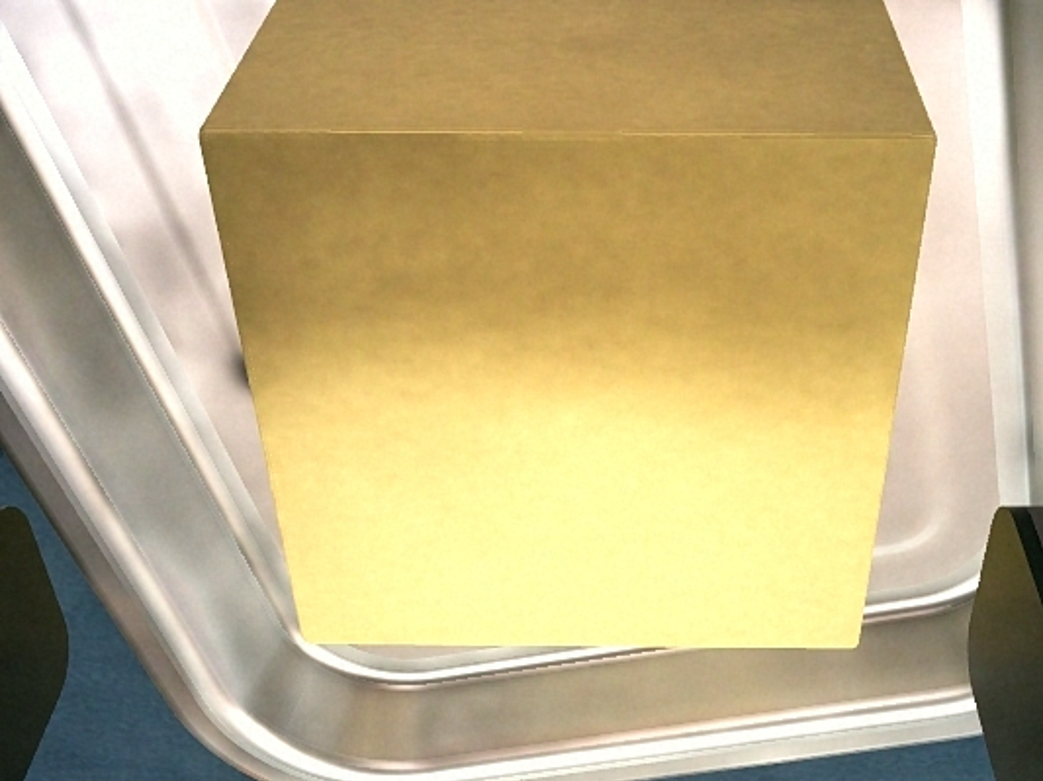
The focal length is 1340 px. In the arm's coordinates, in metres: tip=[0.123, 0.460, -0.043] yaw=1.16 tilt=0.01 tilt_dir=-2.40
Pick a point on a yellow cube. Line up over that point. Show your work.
Yellow cube: at (638, 406)
Spot straight below the gripper: (531, 402)
Offset right in the image ≈ 0.012 m
Offset up in the image ≈ 0.000 m
Image right, in the arm's axes = (cos(yaw), sin(yaw)) = (cos(1.16), sin(1.16)) = (0.399, 0.917)
Image up, in the arm's axes = (-sin(yaw), cos(yaw)) = (-0.917, 0.399)
Move = offset right × image right + offset up × image up = 0.012 × (0.399, 0.917) + 0.000 × (-0.917, 0.399) = (0.005, 0.011) m
New position = tip + move = (0.123, 0.460) + (0.005, 0.011) = (0.128, 0.471) m
Distance to move = √(0.005² + 0.011²) = 0.012 m
Lined up before the move (within 0.02 m)? 0.012 < 0.02, so yes
